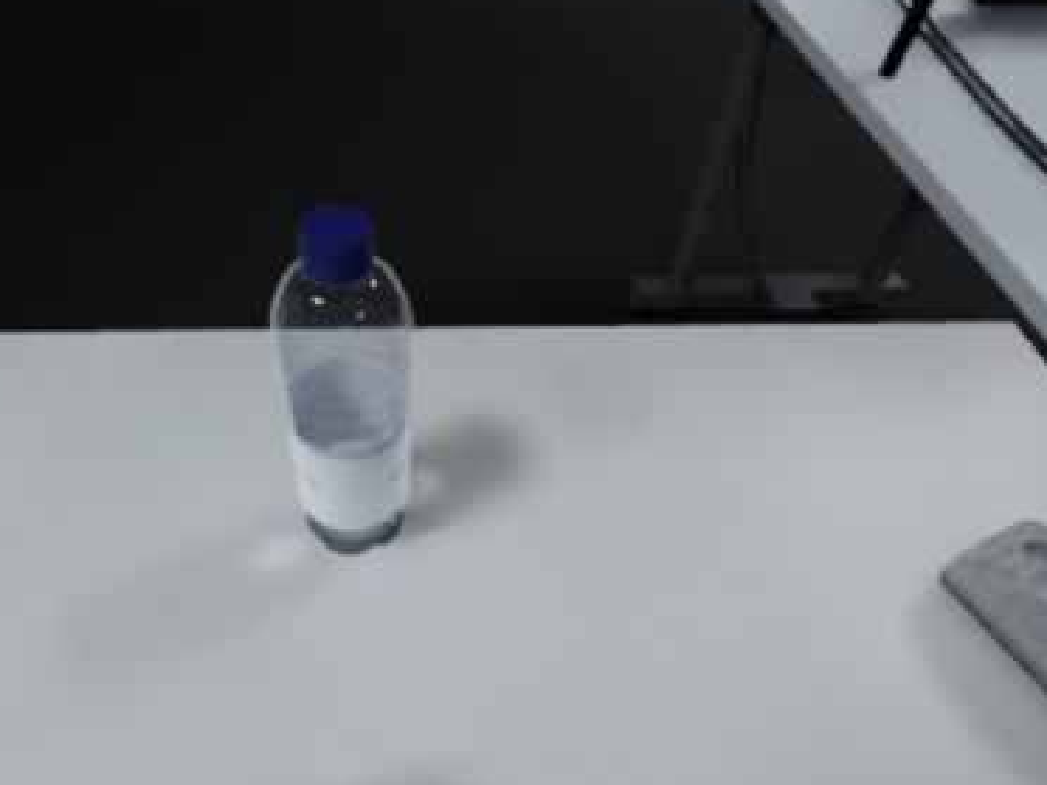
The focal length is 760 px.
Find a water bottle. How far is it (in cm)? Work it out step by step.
Position in the image: (336, 403)
Opposite edges: (284, 405), (410, 405)
Size in the image = 410 - 284 = 126 px
Real size ≈ 5.8 cm
Depth = focal length × real size / size in the image = 760 × 5.8 / 126 = 35.0 cm
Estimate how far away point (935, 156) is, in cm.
73.4
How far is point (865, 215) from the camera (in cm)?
196.9
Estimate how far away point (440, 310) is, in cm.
165.2
